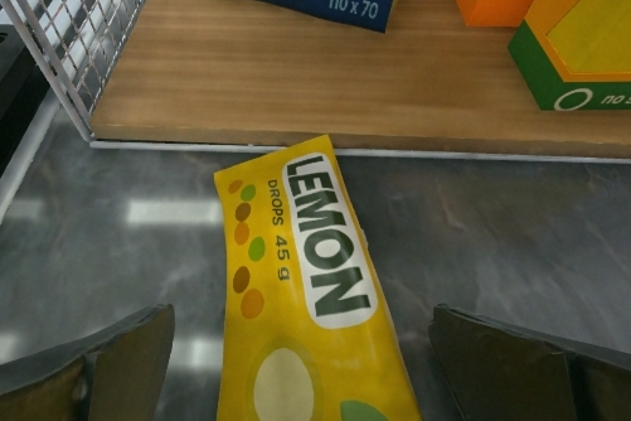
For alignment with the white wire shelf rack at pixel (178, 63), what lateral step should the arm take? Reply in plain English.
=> Lining my fingers up with the white wire shelf rack at pixel (178, 63) takes a sideways move of 5.9 cm left.
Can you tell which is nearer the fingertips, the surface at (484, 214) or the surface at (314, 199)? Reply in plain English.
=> Of the surface at (314, 199) and the surface at (484, 214), the fingertips are closer to the surface at (314, 199).
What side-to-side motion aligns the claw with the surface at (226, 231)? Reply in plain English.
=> The sideways correction needed to align the end effector with the surface at (226, 231) is 2.7 cm left.
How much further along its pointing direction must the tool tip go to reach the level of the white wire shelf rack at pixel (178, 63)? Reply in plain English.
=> Along the gripper's pointing direction, the white wire shelf rack at pixel (178, 63) lies ahead of the fingertips by 12.1 cm.
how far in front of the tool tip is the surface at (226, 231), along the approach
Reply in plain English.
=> In the pointing direction, the distance still to close between the jaws and the surface at (226, 231) is 3.0 cm.
